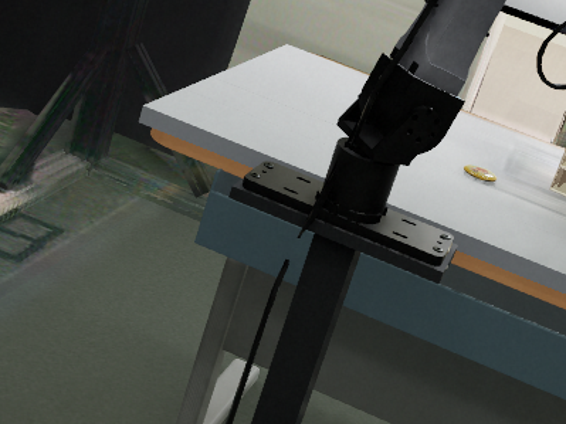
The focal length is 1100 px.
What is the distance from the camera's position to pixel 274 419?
3.608 feet

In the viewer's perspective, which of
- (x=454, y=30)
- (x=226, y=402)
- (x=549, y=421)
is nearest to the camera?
(x=454, y=30)

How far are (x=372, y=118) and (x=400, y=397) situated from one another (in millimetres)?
631

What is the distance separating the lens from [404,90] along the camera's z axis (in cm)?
95.8

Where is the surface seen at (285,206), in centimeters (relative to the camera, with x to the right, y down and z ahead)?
(0.3, -0.5, 101.6)

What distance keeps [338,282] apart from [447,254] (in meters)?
0.106

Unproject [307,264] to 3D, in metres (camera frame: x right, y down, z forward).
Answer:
(0.023, 0.049, 1.042)

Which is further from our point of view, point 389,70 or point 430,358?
point 430,358

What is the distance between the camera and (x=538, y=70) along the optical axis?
115.8cm

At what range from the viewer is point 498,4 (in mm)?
962

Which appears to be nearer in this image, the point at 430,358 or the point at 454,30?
the point at 454,30

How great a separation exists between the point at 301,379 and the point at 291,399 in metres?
0.024

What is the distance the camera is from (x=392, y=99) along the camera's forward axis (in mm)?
970

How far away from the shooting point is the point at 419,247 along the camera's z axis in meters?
0.992

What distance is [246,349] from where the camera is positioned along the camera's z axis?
1582 mm

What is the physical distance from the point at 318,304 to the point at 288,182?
0.119 m

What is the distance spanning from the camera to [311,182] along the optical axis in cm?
106.4

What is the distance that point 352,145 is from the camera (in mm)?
998

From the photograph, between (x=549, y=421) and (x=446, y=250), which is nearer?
(x=446, y=250)

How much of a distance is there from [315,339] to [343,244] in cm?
11.1

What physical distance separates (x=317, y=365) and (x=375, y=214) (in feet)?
0.557

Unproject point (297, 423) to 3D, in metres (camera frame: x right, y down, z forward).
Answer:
(0.015, 0.209, 1.108)

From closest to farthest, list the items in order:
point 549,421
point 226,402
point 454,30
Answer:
point 454,30 < point 549,421 < point 226,402
